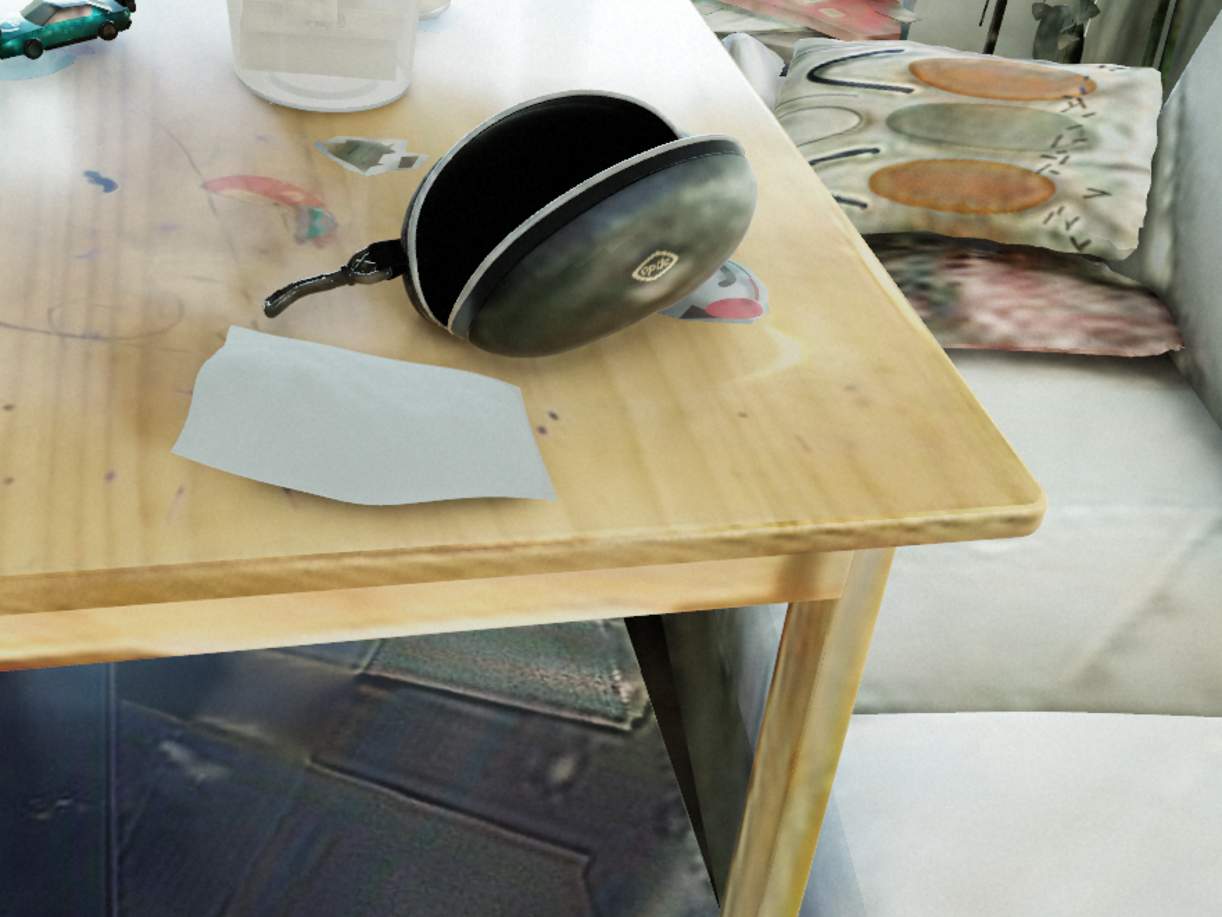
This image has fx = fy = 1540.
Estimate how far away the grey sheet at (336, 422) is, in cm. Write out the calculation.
Physical size ≈ 12.0 cm
Endpoints: (192, 394), (543, 463)
Apparent size = sqrt((543 - 192)^2 + (463 - 394)^2) = 358 px
Distance from the camera = focal length * physical size / apparent size = 1540 * 12.0 / 358 = 51.6 cm
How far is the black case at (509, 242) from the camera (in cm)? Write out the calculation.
Physical size ≈ 9.3 cm
Endpoints: (459, 140), (563, 352)
Apparent size = sqrt((563 - 459)^2 + (352 - 140)^2) = 236 px
Distance from the camera = focal length * physical size / apparent size = 1540 * 9.3 / 236 = 60.7 cm
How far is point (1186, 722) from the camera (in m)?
1.233
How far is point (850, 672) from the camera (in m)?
0.672
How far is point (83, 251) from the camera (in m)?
0.616
